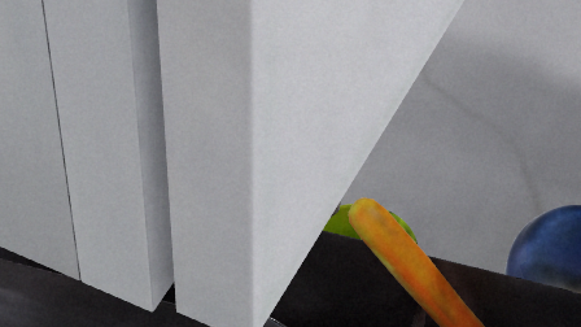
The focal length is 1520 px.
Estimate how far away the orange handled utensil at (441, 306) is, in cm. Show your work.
Actual size ≈ 1.4 cm
Edges: (430, 317), (457, 294)
Apparent size = √((457 - 430)² + (317 - 294)²) = 35 px
Distance = focal length · actual size / apparent size = 1520 · 1.4 / 35 = 60.8 cm
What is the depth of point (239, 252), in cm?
30.8
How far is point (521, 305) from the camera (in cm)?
60.6
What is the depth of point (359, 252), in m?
0.62
